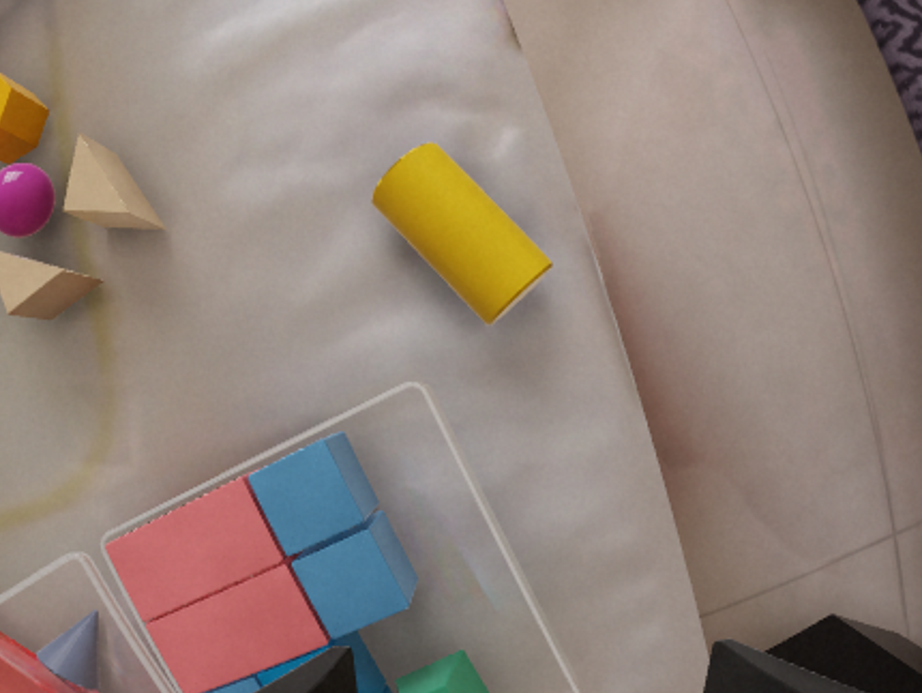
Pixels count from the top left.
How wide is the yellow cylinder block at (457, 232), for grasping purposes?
It measures about 1.9 centimeters.
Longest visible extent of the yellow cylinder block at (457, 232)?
My estimate is 3.9 centimeters.
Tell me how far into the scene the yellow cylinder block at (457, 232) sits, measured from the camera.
13.7 centimeters from the camera.
